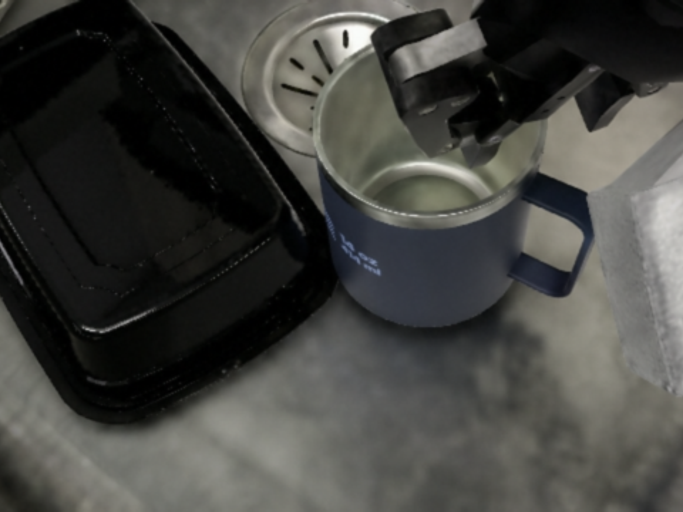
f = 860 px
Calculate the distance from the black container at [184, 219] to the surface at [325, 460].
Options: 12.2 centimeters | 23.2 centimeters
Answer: 12.2 centimeters
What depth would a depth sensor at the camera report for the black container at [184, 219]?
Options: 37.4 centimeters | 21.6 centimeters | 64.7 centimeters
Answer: 37.4 centimeters
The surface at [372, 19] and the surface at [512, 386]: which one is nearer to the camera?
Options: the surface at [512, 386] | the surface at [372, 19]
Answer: the surface at [512, 386]
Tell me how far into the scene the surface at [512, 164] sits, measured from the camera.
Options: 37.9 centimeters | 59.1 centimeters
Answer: 37.9 centimeters
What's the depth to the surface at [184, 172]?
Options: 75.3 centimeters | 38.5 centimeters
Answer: 38.5 centimeters
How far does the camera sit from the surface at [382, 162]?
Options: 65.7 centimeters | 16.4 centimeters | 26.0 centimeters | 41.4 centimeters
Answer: 41.4 centimeters
